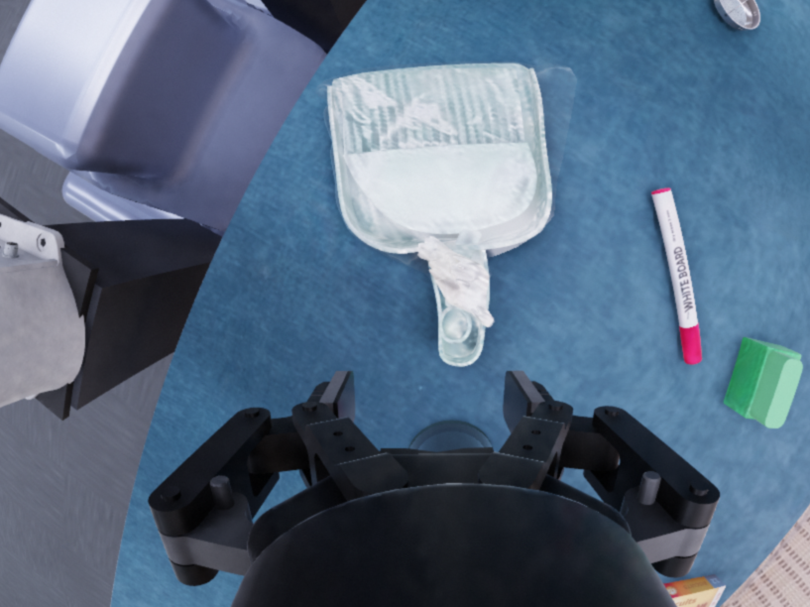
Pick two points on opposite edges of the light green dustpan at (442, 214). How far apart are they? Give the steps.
Real span ~ 13.9 cm
Edges: (340, 214), (554, 214)
Apparent span = 554 - 340 = 214 px
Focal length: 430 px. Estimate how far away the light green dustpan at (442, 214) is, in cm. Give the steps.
Depth = focal length * real span / apparent span = 430 * 13.9 / 214 = 27.9 cm
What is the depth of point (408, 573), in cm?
3.8
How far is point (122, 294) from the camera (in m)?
0.35
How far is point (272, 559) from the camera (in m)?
0.05
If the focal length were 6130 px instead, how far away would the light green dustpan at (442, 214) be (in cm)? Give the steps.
Depth = focal length * real span / apparent span = 6130 * 13.9 / 214 = 398.2 cm
